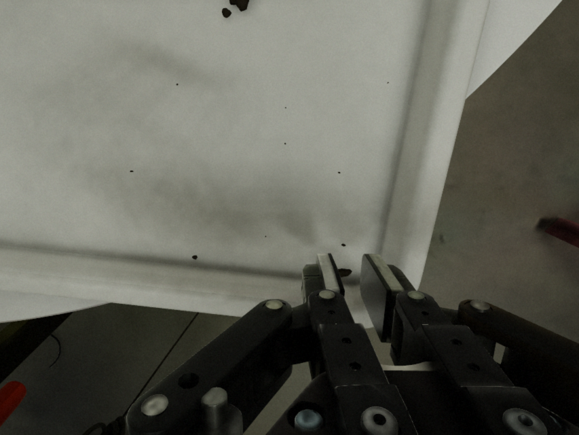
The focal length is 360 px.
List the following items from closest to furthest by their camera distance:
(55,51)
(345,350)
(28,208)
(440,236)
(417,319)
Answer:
(345,350)
(417,319)
(55,51)
(28,208)
(440,236)

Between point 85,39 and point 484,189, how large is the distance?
0.982 meters

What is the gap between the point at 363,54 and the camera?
6.79 inches

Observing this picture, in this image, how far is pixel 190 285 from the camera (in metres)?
0.183

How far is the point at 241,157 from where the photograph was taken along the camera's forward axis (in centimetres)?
18.5

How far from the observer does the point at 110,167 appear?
0.183 metres

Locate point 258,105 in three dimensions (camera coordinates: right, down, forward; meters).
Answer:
(-0.015, -0.056, 0.177)

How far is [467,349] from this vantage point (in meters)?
0.090

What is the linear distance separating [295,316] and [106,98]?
141 millimetres

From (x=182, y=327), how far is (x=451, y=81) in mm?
1032

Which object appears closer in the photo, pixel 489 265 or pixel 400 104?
pixel 400 104

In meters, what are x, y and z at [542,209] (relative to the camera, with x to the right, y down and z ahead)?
(0.655, -0.022, 0.969)

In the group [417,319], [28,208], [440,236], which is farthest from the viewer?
[440,236]

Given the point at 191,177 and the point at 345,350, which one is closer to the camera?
the point at 345,350

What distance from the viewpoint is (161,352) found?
3.475ft

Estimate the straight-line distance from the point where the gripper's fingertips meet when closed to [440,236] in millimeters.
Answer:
895

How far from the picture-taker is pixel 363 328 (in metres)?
0.097

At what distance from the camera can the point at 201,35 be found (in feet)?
0.548

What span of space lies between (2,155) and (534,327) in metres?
0.241

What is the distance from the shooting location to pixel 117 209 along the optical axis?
19.0 cm

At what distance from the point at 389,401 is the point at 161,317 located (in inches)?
41.85

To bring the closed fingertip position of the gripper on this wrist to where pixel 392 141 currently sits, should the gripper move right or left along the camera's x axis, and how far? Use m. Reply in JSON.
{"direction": "right", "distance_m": 0.026}

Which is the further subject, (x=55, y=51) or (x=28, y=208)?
(x=28, y=208)

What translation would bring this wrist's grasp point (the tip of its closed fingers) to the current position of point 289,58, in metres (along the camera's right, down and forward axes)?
(-0.026, -0.102, 0.003)

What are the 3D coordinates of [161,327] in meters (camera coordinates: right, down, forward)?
(-0.376, 0.324, 1.035)

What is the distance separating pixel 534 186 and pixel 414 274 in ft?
3.145

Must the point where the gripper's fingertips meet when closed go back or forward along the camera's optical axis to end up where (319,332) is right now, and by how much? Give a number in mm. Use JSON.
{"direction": "back", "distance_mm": 71}
